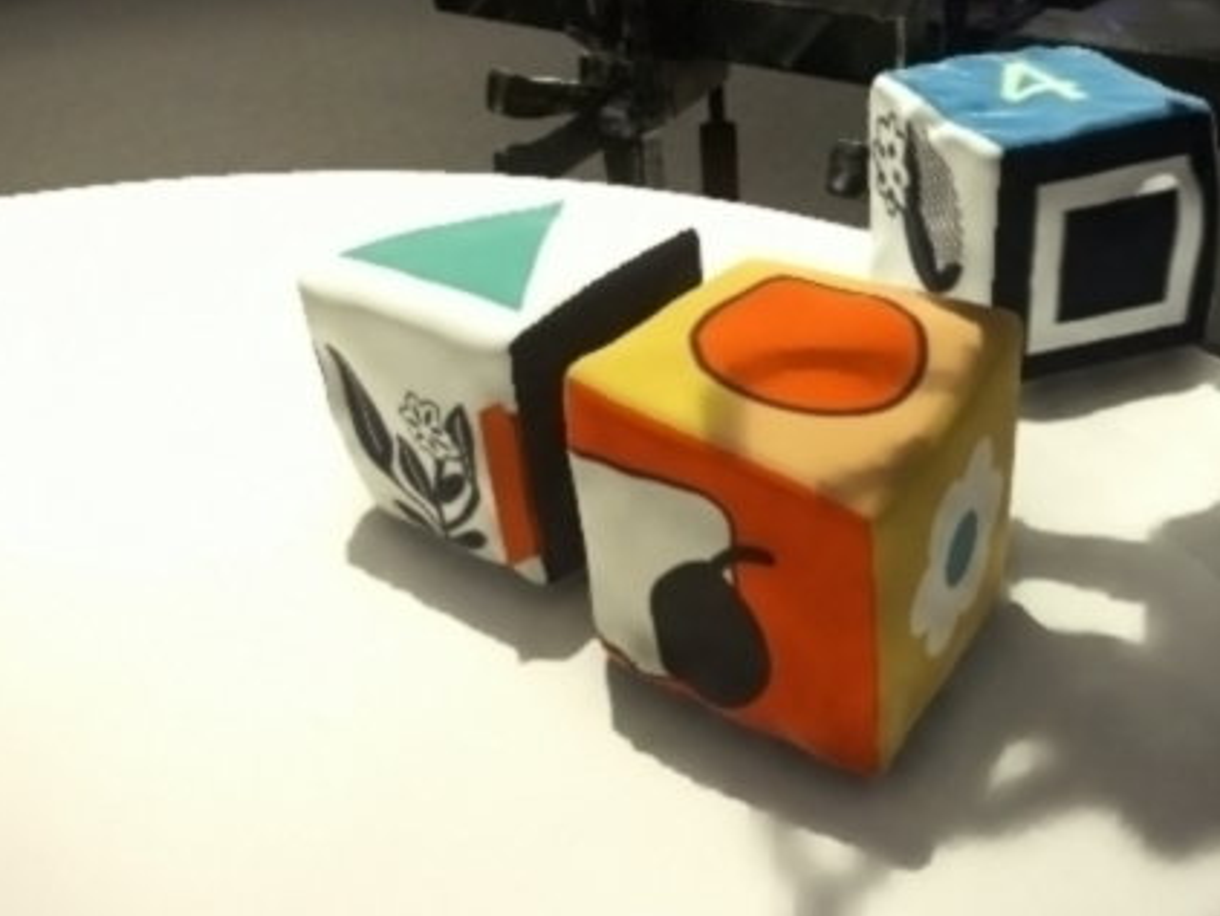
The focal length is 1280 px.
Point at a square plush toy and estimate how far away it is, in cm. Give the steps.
Location: (1019, 206)
Endpoints: (870, 215), (1219, 215)
Size in the image = 1219 - 870 = 349 px
True size ≈ 11.0 cm
Depth = focal length × true size / size in the image = 1280 × 11.0 / 349 = 40.3 cm
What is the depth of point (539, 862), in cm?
26.0
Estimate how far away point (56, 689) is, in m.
0.318
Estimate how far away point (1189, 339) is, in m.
0.407
